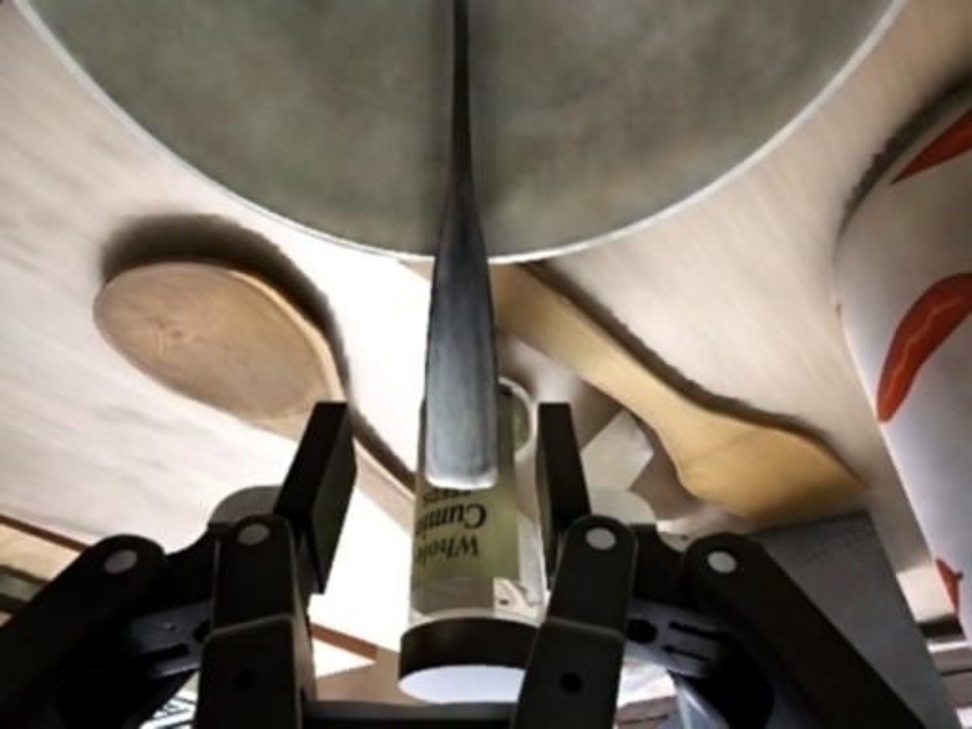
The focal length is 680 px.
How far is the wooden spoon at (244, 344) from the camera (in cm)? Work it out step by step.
Real size ≈ 8.4 cm
Endpoints: (102, 287), (341, 384)
Size in pixels = sqrt((341 - 102)^2 + (384 - 287)^2) = 258 px
Depth = focal length * real size / size in pixels = 680 * 8.4 / 258 = 22.1 cm
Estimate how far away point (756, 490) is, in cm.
32.9
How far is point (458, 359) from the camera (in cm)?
15.7
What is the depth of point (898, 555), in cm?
39.5
